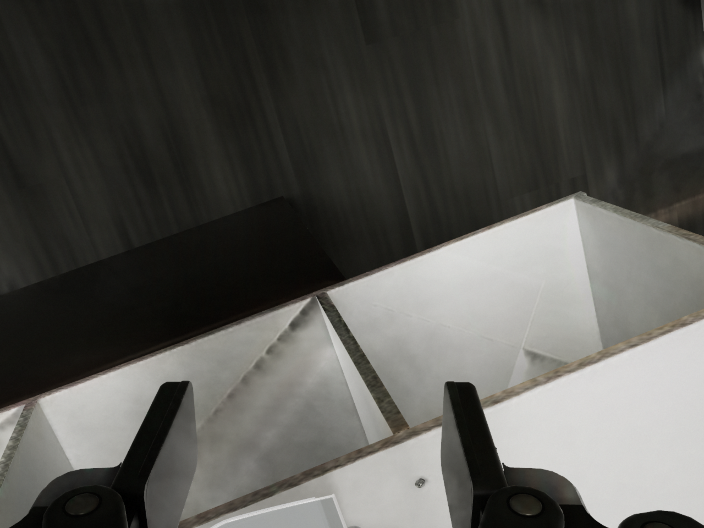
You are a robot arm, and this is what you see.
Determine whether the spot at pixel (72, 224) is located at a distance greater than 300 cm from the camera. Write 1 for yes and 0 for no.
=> 0
